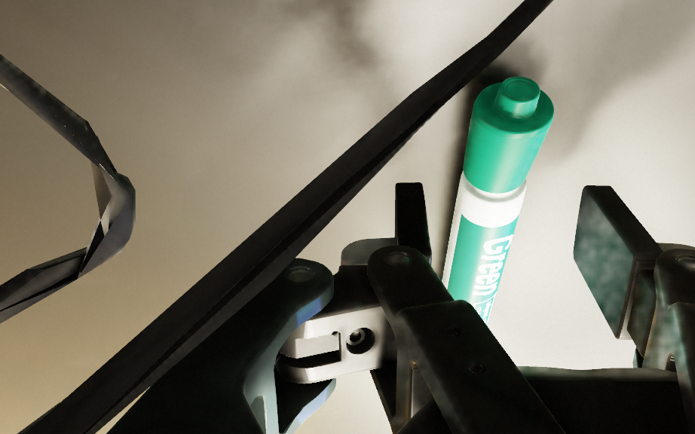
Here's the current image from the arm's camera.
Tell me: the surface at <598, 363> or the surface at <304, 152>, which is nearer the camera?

The surface at <304, 152>

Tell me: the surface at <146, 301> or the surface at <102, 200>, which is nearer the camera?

The surface at <102, 200>

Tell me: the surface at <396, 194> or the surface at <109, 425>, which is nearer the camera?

The surface at <396, 194>

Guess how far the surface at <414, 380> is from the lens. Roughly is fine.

Approximately 10 cm

